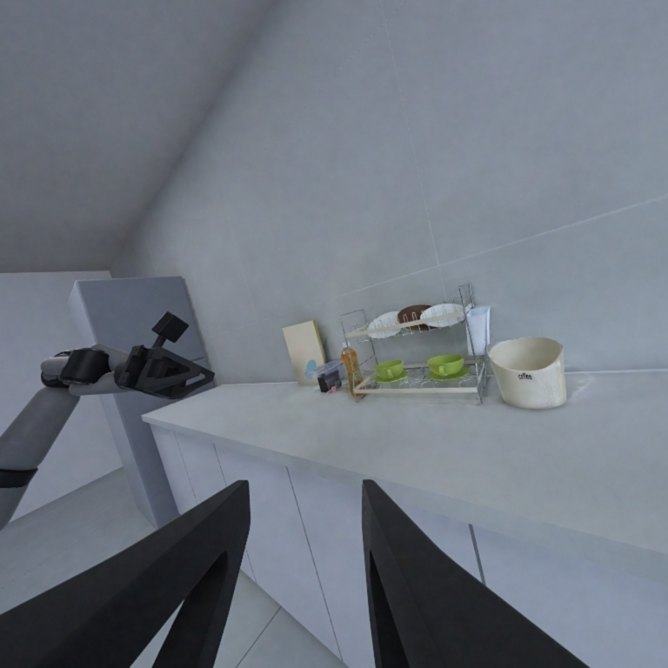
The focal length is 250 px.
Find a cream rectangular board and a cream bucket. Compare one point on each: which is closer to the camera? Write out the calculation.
Cream rectangular board: at (301, 350), depth ≈ 134.4 cm
Cream bucket: at (535, 364), depth ≈ 68.2 cm
Comparison: 68.2 < 134.4
Closer: cream bucket
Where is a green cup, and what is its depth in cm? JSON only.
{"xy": [448, 364], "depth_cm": 76.1}
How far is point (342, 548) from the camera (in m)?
0.676
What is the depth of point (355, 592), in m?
0.684
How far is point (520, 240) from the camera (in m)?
0.733
